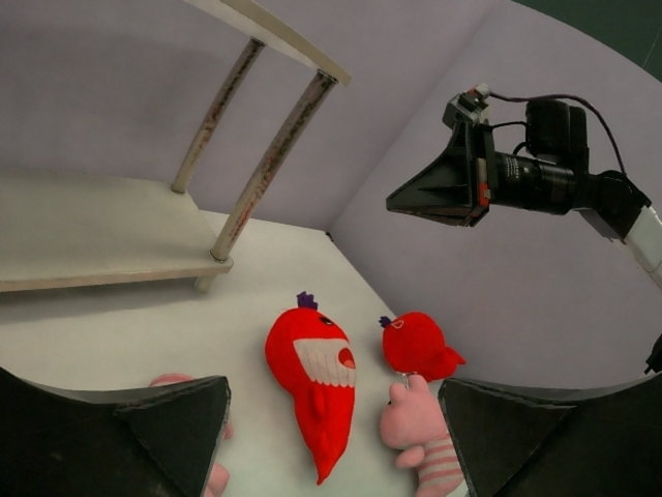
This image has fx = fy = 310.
Let me know the depth of the red stuffed toy at x=290, y=347. Report lengths in cm. Roughly is fine.
34cm from the camera.

Camera distance of pixel x=294, y=295, in cm? Roughly is fine.
Depth: 56cm.

the depth at pixel x=380, y=411, in cm? Roughly is fine.
Roughly 44cm.

From this vantage point, how far off is pixel x=367, y=411, in cm? Roughly is fine.
It's 43cm away.

In this image, which is closer: pixel x=102, y=261 or pixel x=319, y=152?
Going with pixel x=102, y=261.

